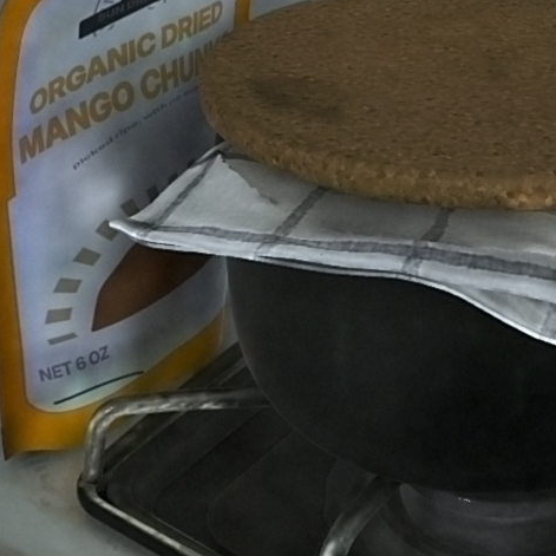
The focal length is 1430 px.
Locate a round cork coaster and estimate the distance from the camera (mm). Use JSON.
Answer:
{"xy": [554, 120], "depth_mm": 408}

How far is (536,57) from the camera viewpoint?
45.5 cm

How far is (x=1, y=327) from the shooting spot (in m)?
0.467

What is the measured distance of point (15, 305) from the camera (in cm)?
46.5

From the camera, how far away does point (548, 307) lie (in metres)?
0.351

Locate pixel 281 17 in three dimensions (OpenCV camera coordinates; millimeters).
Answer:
(1, -92, 498)

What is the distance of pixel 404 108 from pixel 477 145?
0.034m

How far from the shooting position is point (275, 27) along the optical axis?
19.18 inches

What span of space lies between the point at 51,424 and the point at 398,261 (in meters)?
0.195

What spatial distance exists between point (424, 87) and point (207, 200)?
8.2cm

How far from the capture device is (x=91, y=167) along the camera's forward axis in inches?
17.97

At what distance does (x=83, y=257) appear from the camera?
0.469 meters

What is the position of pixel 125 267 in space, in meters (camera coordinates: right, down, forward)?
(-0.051, -0.004, 0.482)

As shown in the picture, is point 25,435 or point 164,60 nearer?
point 164,60

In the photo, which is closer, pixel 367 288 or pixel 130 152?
pixel 367 288

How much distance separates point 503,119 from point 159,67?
0.121 metres

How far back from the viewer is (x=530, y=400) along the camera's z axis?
400 mm
